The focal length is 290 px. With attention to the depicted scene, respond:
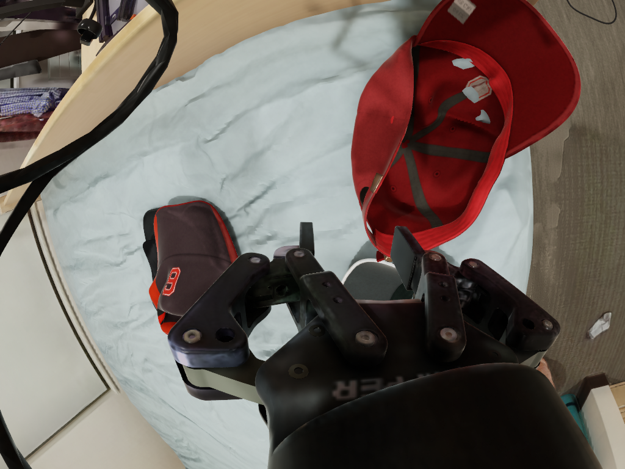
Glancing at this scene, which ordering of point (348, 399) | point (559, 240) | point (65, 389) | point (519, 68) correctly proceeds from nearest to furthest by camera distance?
point (348, 399)
point (519, 68)
point (559, 240)
point (65, 389)

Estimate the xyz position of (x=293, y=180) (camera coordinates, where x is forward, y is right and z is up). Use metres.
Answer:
(0.367, -0.025, 0.070)

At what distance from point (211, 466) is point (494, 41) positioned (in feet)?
5.478

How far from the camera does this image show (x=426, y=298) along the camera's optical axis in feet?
0.306

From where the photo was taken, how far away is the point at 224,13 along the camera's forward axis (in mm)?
222

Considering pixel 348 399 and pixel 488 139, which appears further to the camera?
pixel 488 139

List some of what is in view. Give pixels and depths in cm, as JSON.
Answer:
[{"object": "red cap", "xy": [531, 87], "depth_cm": 18.6}]

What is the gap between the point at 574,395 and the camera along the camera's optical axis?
1001 mm

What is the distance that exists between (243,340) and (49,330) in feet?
5.982

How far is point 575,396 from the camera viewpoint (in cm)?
99.5

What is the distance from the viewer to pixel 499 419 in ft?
0.097

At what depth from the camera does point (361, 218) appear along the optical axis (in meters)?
0.352

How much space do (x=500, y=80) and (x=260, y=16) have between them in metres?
0.257

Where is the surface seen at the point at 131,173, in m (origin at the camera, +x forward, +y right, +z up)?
(0.477, -0.351, 0.119)

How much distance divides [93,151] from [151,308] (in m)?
0.409

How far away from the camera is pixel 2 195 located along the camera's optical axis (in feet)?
2.757

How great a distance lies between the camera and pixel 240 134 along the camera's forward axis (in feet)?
1.170

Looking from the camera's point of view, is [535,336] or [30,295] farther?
[30,295]
